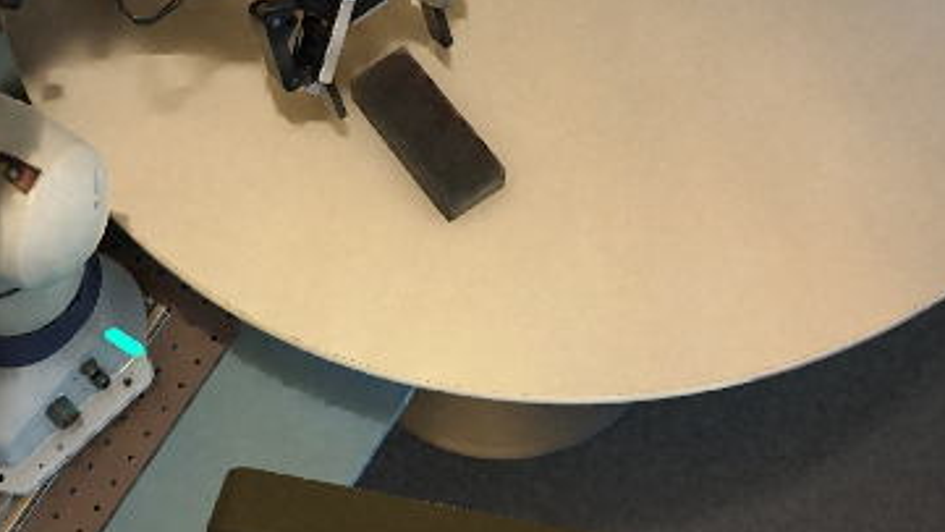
Please work out how wide the black eraser block is. Tell me briefly.
About 53 mm, judging by the image.

Please estimate the real-world length of the black eraser block, taking its longest visible dimension. Tell me briefly.
It measures roughly 127 mm.

